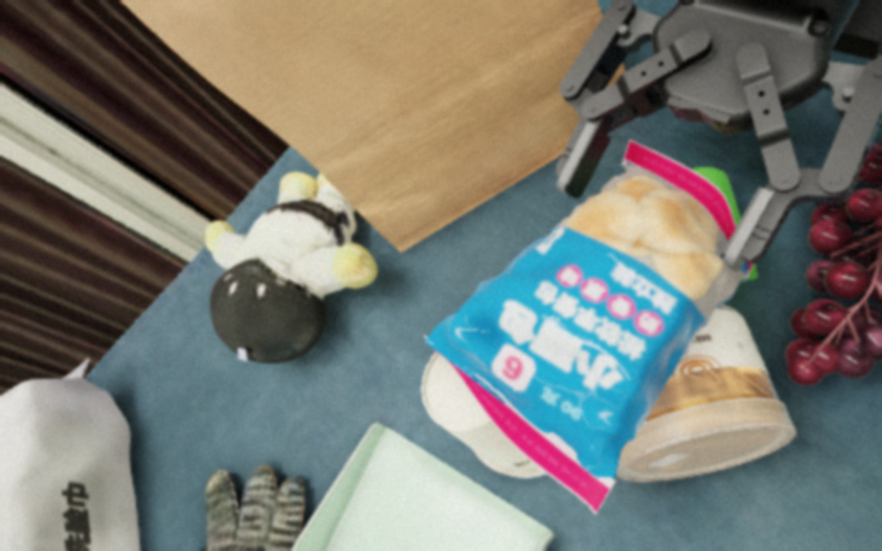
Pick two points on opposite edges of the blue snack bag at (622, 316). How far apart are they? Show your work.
Physical span: about 16.5 cm
Opposite edges: (501, 433), (732, 212)
Span in the image = sqrt((732 - 501)^2 + (433 - 212)^2) = 320 px
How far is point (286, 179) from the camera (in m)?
0.537
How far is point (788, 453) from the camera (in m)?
0.329
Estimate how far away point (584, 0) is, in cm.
36.8
